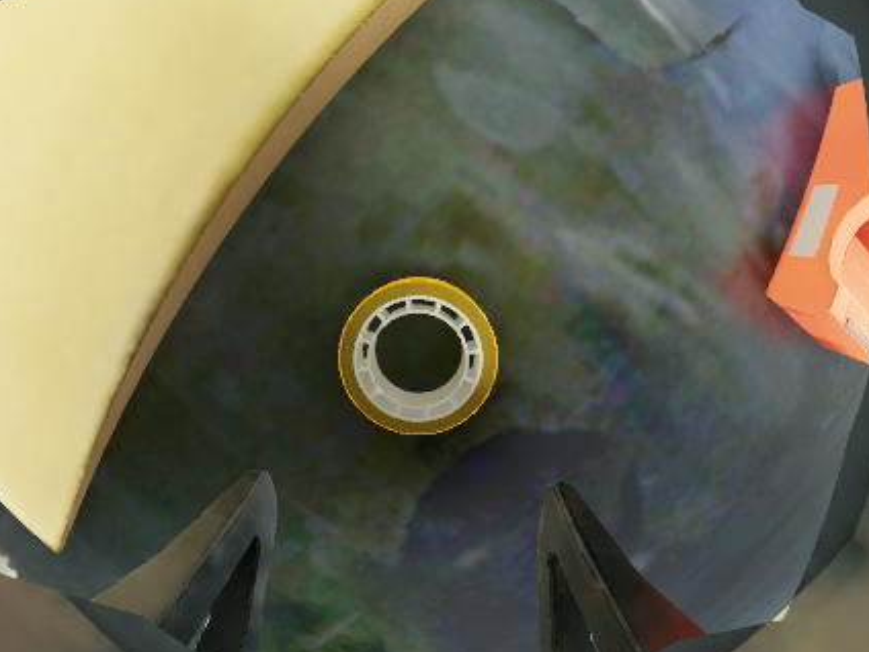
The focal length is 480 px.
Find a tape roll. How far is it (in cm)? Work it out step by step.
Location: (468, 398)
Opposite edges: (362, 412), (473, 302)
Size in pixels = √((473 − 362)² + (412 − 302)²) = 156 px
Real size ≈ 4.2 cm
Depth = focal length × real size ÷ size in pixels = 480 × 4.2 ÷ 156 = 12.9 cm
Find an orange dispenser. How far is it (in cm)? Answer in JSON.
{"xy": [851, 175], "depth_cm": 9.9}
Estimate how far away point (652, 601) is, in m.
0.063
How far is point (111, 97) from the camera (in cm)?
9.7
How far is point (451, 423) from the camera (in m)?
0.130
